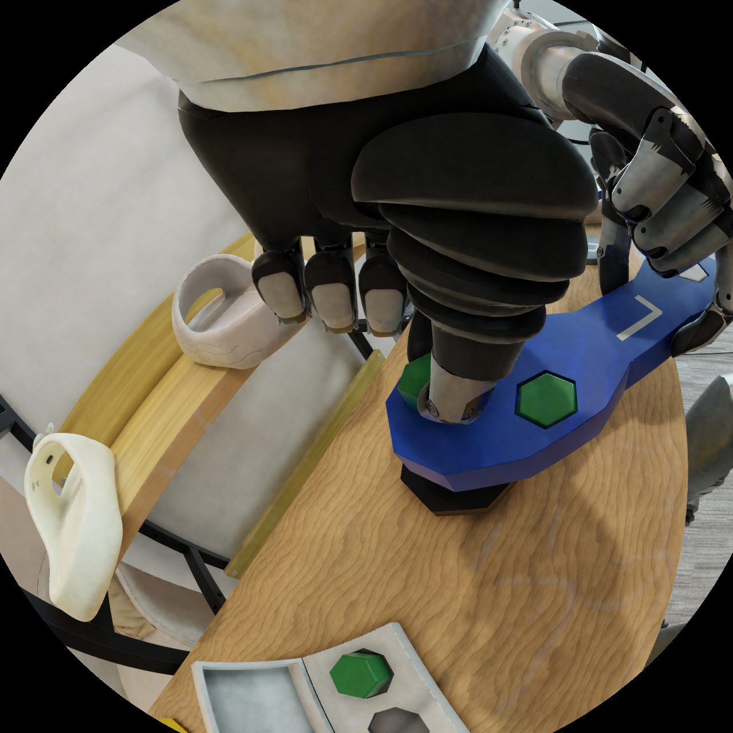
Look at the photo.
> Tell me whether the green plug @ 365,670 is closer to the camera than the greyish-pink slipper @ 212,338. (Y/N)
Y
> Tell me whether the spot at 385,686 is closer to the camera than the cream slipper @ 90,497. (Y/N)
Y
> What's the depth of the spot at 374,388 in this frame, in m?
0.238
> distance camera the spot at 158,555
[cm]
33.8
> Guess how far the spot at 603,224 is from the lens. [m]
0.095
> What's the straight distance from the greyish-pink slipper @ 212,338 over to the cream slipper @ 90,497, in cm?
13.7
